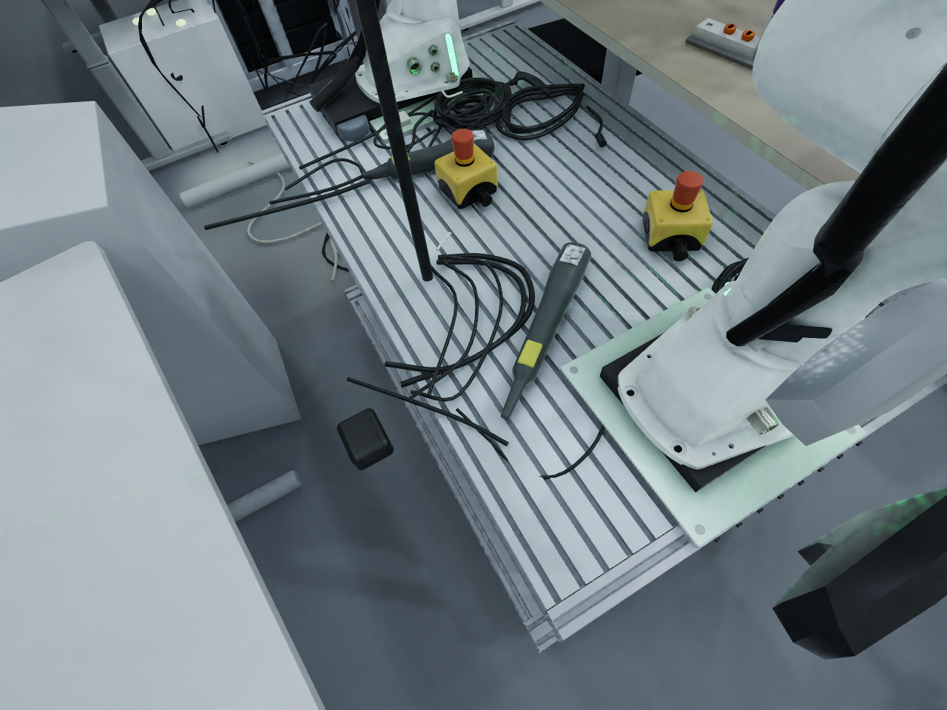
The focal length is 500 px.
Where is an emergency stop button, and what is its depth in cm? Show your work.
Pixel: (470, 178)
Opposite edges: (450, 153), (489, 204)
Apparent span = √((489 − 450)² + (204 − 153)²) = 64 px
Physical span ≈ 10.5 cm
Depth = focal length × physical span / apparent span = 500 × 10.5 / 64 = 82.0 cm
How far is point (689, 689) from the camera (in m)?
1.07
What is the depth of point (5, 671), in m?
0.49
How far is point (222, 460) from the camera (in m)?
1.42
